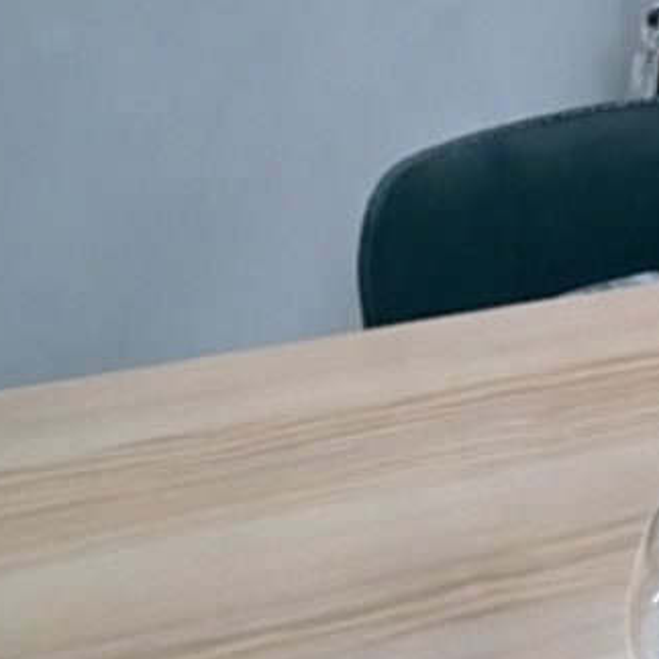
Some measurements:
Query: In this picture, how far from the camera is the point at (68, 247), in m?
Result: 1.007 metres
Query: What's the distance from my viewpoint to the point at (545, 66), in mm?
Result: 1675 millimetres
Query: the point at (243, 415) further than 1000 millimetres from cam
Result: no
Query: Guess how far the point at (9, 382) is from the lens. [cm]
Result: 100.1 centimetres
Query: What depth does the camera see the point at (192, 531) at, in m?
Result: 0.436 metres
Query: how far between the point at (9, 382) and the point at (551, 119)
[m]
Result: 0.648 metres
